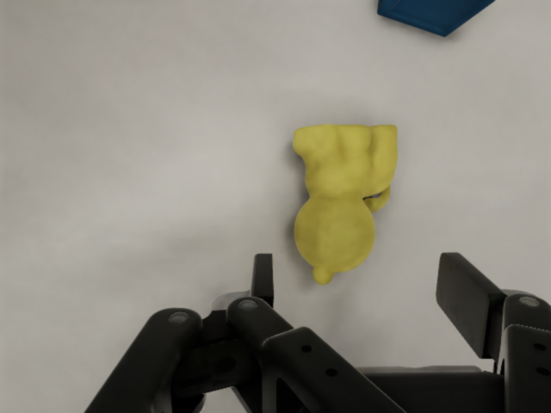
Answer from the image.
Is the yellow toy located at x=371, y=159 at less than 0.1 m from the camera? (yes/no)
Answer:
no
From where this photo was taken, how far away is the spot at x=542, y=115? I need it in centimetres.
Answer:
About 31.2 cm.
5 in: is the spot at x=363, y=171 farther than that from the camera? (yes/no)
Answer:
yes
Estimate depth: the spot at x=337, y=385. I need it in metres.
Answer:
Close to 0.080 m.
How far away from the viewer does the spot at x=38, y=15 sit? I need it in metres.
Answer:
It's about 0.220 m away.
